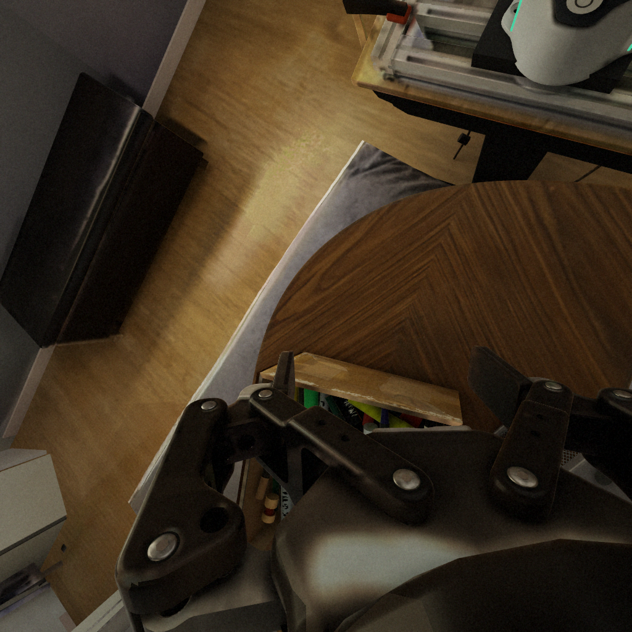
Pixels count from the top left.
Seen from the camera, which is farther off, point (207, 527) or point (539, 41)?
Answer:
point (539, 41)
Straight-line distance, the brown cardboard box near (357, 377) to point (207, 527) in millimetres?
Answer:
282
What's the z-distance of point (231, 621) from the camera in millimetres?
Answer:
61
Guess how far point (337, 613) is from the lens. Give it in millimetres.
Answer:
51
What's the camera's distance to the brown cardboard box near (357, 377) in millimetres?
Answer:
340
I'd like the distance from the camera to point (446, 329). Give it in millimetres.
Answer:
361
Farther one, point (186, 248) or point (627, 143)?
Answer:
point (186, 248)
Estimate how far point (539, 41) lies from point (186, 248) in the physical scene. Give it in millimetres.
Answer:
1737
